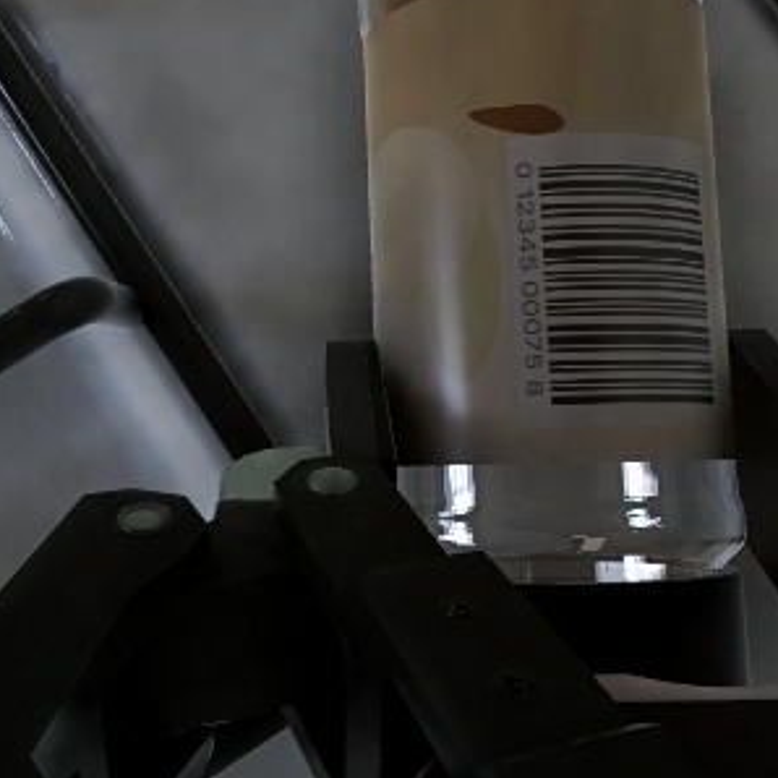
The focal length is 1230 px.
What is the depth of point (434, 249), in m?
0.147
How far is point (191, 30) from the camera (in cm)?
19.2
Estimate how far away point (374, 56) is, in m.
0.160
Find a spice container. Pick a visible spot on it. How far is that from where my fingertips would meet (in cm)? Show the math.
Where the fingertips would meet: pixel (534, 396), depth ≈ 16.8 cm
Spice container: pixel (507, 95), depth ≈ 14.3 cm
Ahead = object depth − fingertip depth = 14.3 − 16.8 = -2.5 cm
Right of the fingertips ≈ -0.9 cm
Down from the fingertips ≈ -3.7 cm
Distance = √(ahead² + right² + down²) = √((-2.5)² + (-0.9)² + (-3.7)²) = 4.6 cm
